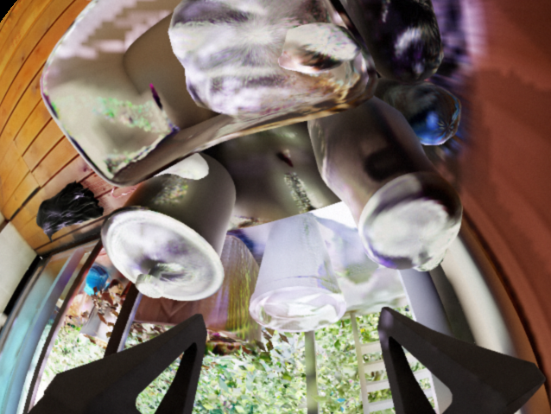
(1) Fingertips to the pot at pixel column 174, row 199, what's the distance? Answer in a sentence.
Solution: Distance is 23.0 centimeters.
(2) Guess how far the white cloth at pixel column 272, row 51 is from the lens. Tell me briefly.
Solution: Close to 16.5 centimeters.
(3) how much do we translate the arm in the plane normal to the approach direction to target the brownish-grey cylindrical container at pixel column 349, row 160
Answer in a sentence.
Solution: That's 4.9 centimeters right and 6.6 centimeters up.
(4) The round lid at pixel column 141, row 253: how far in front of the fingers, along the direction the hand points? Tell me briefly.
Solution: Something like 14.4 centimeters.
(5) fingertips to the round whitish lid at pixel column 426, row 219 under 14 centimeters?
Solution: Yes.
(6) Measured only along the gripper's pointing direction, how far away from the fingertips is the brownish-grey cylindrical container at pixel column 349, row 160? Answer in a sentence.
Solution: I'd say 11.4 centimeters.
(7) What is the forward (approach-axis) distance from the jaw tips to the spot at column 118, row 96? Answer in a sentence.
Solution: That'd be 21.6 centimeters.
(8) Nearer to the end effector: the spot at column 235, row 103 or the spot at column 441, row 178? Answer in a sentence.
Solution: The spot at column 441, row 178, it's closer.
